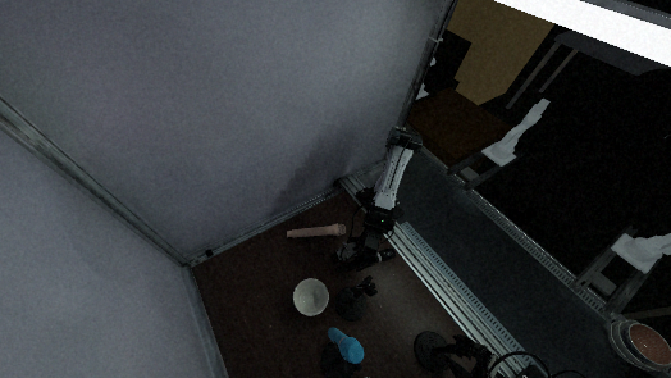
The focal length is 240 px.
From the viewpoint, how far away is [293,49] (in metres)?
0.594

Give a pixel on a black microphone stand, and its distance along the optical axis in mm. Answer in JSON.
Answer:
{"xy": [424, 344], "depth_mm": 776}

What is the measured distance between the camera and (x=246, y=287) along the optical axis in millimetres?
832

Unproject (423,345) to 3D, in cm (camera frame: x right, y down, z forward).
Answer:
(27.3, 50.2, 77.4)

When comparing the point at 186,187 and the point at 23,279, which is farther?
the point at 186,187

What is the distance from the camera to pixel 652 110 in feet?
4.648

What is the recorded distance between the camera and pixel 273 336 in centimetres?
75.3

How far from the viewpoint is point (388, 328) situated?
80.7 cm

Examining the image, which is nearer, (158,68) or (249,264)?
(158,68)

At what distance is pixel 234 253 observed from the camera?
2.961 feet

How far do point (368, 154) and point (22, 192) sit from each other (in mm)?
1044

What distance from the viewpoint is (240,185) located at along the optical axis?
806mm

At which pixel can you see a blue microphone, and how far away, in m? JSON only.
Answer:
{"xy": [352, 350], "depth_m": 0.486}

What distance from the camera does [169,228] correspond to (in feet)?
2.477

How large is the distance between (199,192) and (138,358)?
1.433 ft

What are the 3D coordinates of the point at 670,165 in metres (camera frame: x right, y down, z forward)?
(1.768, -0.113, 1.426)

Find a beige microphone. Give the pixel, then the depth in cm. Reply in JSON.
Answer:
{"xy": [341, 230], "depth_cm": 96.1}

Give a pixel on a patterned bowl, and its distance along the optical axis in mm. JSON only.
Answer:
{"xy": [638, 344], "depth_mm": 838}

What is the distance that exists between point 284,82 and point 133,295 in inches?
23.95

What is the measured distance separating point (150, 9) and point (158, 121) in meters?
0.208

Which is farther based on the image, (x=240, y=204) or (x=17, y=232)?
(x=240, y=204)
